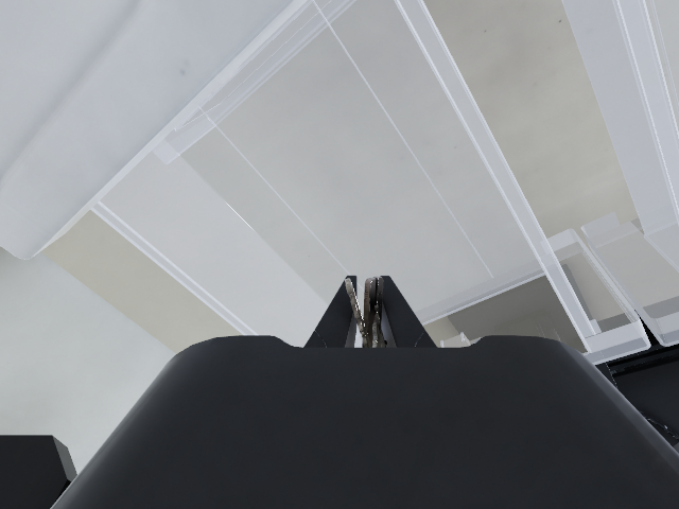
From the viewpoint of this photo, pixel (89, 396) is 446 mm away.
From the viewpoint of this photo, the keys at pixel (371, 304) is 122 mm away.
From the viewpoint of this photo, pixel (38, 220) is 126 mm away.
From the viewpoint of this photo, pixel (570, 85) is 281 mm away.
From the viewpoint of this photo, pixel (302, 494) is 20 mm away.
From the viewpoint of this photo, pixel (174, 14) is 84 mm away.
